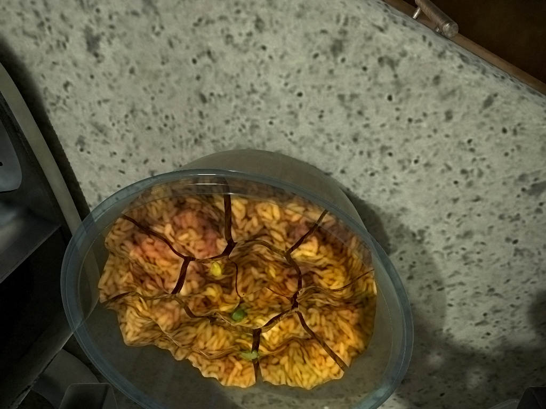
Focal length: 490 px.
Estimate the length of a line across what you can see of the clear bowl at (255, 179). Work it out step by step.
Physical span ≈ 14.6 cm
Edges: (60, 279), (400, 279)
Apparent span = 400 − 60 = 340 px
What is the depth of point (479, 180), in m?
0.244
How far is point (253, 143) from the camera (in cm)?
25.1
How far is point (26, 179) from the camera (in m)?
0.255
